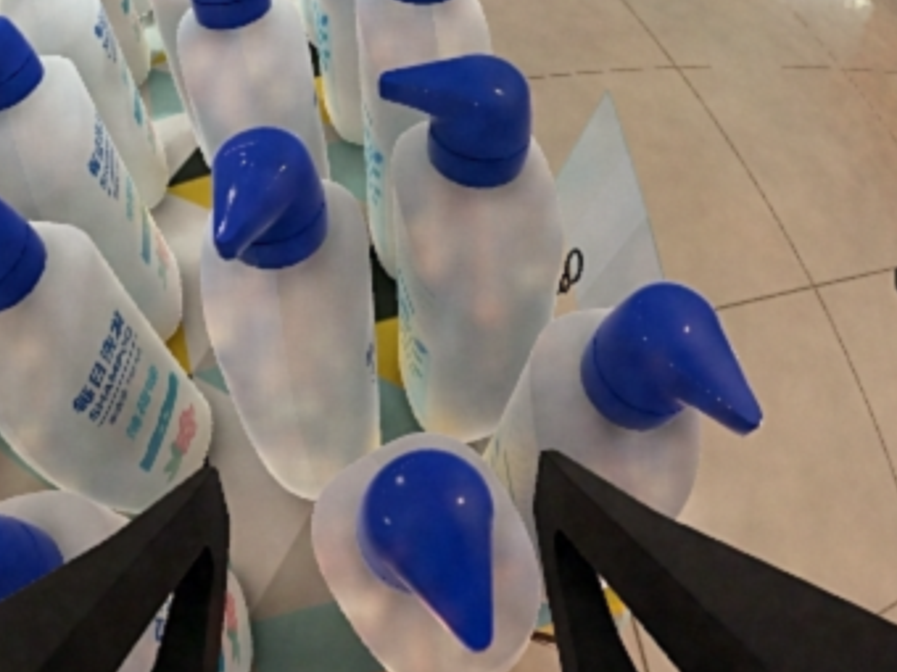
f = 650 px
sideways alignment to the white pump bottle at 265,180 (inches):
left: 1.2
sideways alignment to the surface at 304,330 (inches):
left: 0.9
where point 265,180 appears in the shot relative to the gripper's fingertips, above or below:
above
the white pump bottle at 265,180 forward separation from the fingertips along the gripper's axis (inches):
3.6
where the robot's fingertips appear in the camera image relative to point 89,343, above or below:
below
